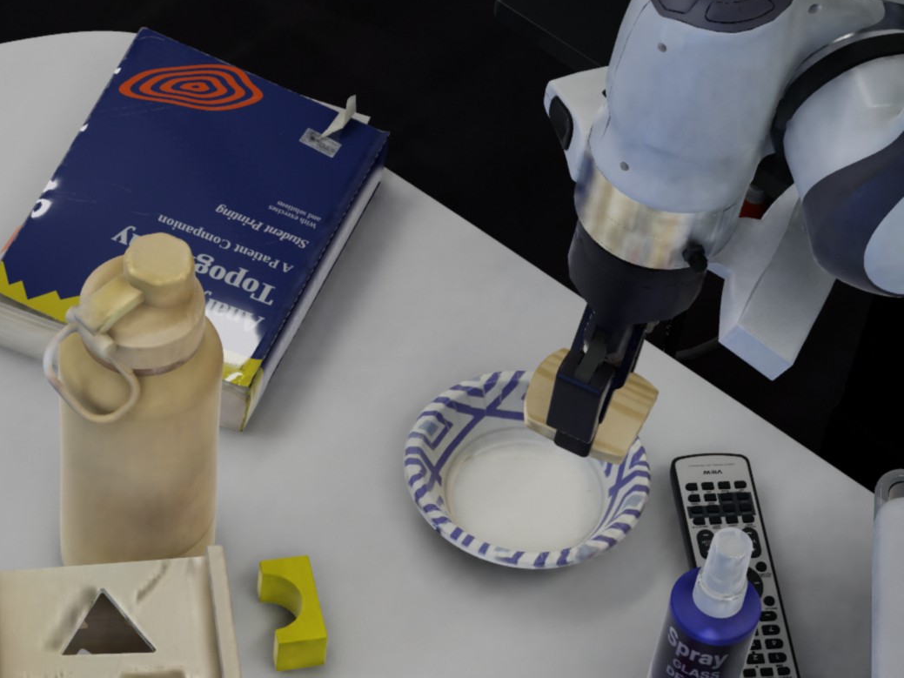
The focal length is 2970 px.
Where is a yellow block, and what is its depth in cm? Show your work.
Location: (300, 595)
Endpoints: (279, 558), (305, 667)
Span in the image = √((305 - 279)² + (667 - 558)²) = 112 px
True span ≈ 6.6 cm
Distance = focal length · true span / span in the image = 2970 · 6.6 / 112 = 175.0 cm
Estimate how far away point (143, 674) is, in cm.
158.2
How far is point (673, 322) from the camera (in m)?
1.946
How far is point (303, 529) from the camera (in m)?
1.813
